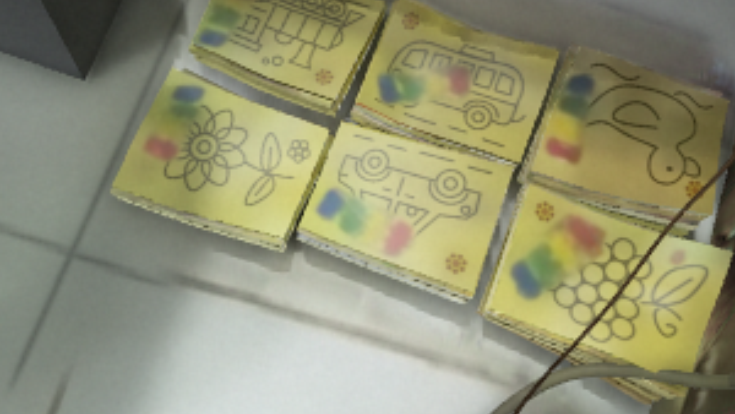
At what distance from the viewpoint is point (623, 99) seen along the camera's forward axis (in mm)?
516

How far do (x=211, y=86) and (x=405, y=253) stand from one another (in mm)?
169

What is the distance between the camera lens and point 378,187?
48.2 centimetres

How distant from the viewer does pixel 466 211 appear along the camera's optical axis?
0.478 m

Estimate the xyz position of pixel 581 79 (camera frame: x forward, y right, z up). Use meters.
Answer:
(0.516, 0.144, 0.086)

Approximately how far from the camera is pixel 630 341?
1.496ft

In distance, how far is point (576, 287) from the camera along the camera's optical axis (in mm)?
474

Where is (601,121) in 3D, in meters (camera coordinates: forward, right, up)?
(0.513, 0.156, 0.057)

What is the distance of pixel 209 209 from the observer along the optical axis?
0.470m

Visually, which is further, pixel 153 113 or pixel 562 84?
pixel 562 84

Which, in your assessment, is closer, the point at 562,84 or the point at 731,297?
the point at 731,297

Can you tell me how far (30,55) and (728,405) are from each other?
48.1cm

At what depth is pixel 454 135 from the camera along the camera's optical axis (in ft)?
1.630

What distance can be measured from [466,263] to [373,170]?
0.083 m

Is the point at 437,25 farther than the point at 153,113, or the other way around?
the point at 437,25

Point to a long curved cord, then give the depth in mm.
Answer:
(599, 371), 455 mm

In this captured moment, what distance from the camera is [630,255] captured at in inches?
18.78

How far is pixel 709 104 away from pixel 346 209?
0.843 ft
